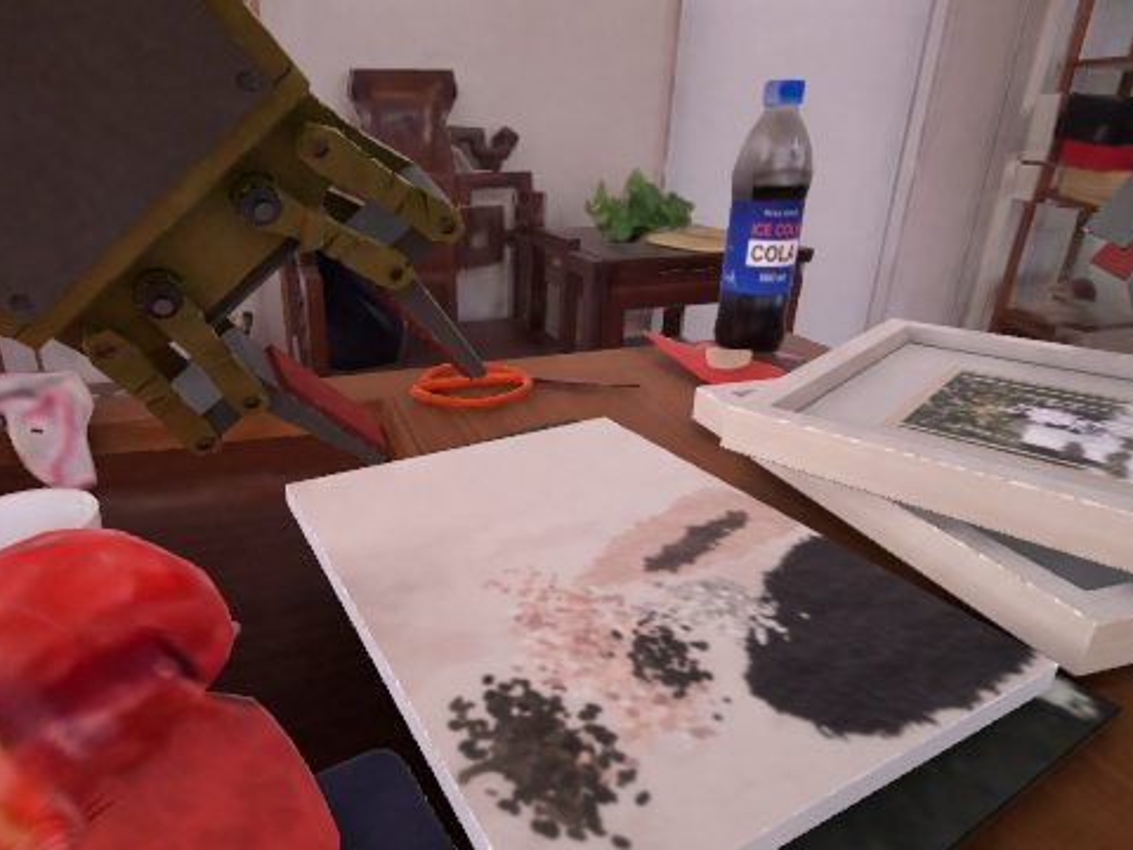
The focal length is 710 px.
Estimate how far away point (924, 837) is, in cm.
19.5
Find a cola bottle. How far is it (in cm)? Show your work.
Pixel: (761, 185)
Opposite edges: (729, 221), (799, 233)
Size in pixels = √((799 - 729)² + (233 - 221)²) = 71 px
Actual size ≈ 5.8 cm
Distance from the camera = focal length · actual size / size in pixels = 710 · 5.8 / 71 = 58.0 cm
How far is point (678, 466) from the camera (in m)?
0.387
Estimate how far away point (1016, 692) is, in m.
0.233
